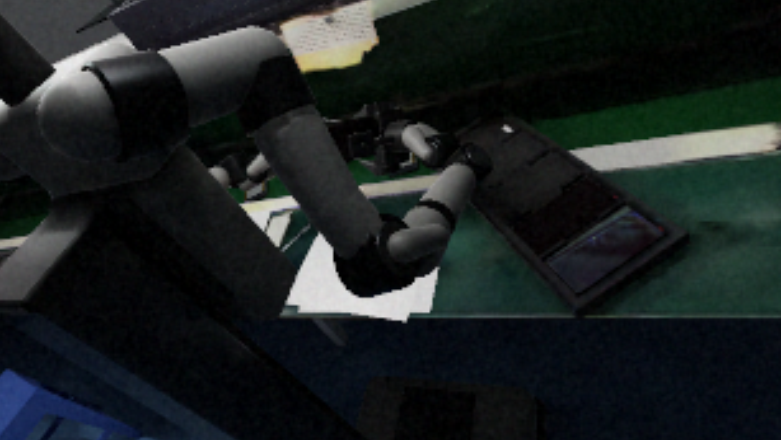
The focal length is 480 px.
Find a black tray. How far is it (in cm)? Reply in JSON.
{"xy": [510, 148], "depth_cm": 99.7}
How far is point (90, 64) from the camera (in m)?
0.418
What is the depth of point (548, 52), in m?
1.160
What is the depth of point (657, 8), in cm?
103.4
